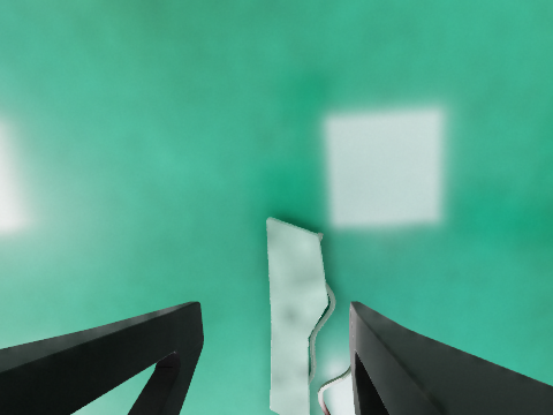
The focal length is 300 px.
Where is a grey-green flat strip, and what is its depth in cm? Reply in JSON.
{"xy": [297, 250], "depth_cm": 13.5}
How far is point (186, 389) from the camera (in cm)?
7.8
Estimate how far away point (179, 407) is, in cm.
7.5
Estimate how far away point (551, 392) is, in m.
0.030
